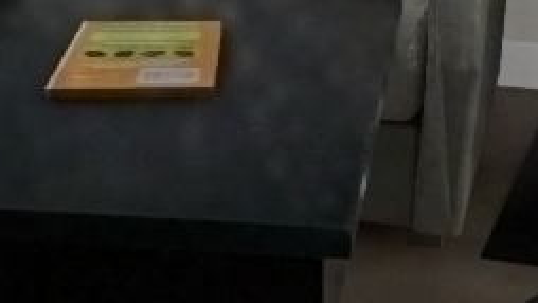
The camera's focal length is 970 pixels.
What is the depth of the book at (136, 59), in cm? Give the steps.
Physical size ~ 13.2 cm
Edge pixels: (61, 60), (217, 58)
Size in pixels = sqrt((217 - 61)**2 + (60 - 58)**2) = 156 px
Depth = focal length * physical size / size in pixels = 970 * 13.2 / 156 = 82.1 cm
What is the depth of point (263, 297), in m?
0.635
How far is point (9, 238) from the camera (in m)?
0.605
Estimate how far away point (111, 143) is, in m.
0.691
